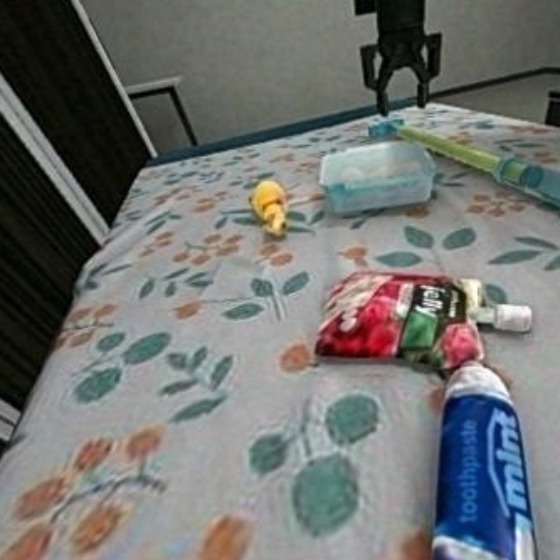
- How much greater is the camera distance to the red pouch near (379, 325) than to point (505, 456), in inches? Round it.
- 4 in
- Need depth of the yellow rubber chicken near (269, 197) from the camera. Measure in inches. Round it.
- 16 in
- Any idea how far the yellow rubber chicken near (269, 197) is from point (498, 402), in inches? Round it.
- 13 in
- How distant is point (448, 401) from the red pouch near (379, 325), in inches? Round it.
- 3 in
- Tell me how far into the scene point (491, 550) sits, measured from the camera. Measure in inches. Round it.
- 3 in
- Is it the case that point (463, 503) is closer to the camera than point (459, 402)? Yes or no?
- yes
